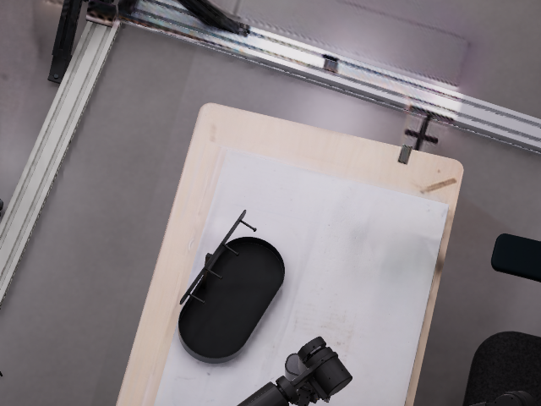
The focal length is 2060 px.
The z-distance from the camera to the black stand at (242,297) is 437cm.
The scene depth at pixel (199,341) is 432cm.
In camera coordinates, pixel (241,271) has a depth of 440cm.
The scene depth at pixel (223,359) is 429cm.
As the crow flies, pixel (510,264) to the black stand at (242,297) is 57cm.
The distance from the camera to pixel (525,274) is 438cm.
In the real scene, pixel (199,341) and pixel (223,359) are separated by 7cm, point to point.
The camera is separated from pixel (510,264) by 438cm.
